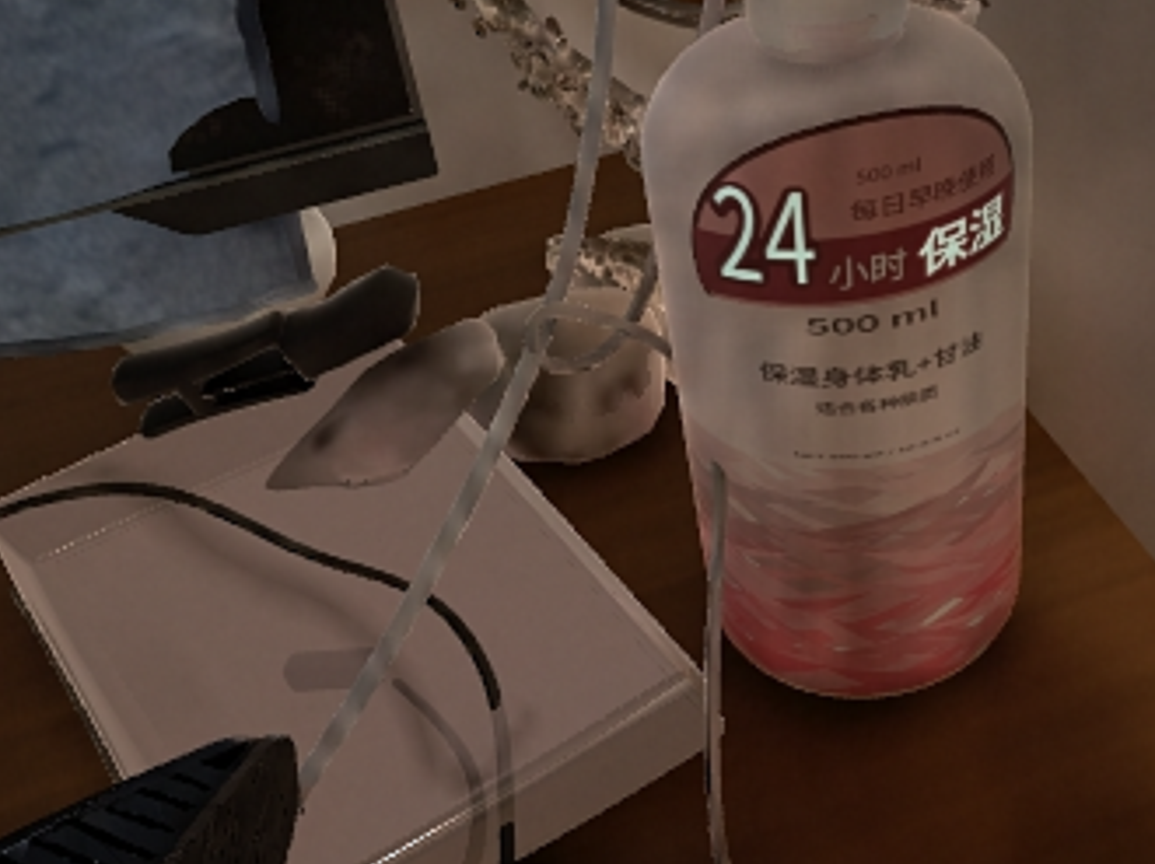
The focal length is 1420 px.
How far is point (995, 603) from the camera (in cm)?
28.6
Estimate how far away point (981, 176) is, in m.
0.22
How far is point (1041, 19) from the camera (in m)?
0.31
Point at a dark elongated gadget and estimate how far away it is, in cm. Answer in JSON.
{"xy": [250, 358], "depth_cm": 31.5}
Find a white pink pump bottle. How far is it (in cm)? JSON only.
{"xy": [845, 190], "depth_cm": 21.2}
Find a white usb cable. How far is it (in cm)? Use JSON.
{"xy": [719, 484], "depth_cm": 25.8}
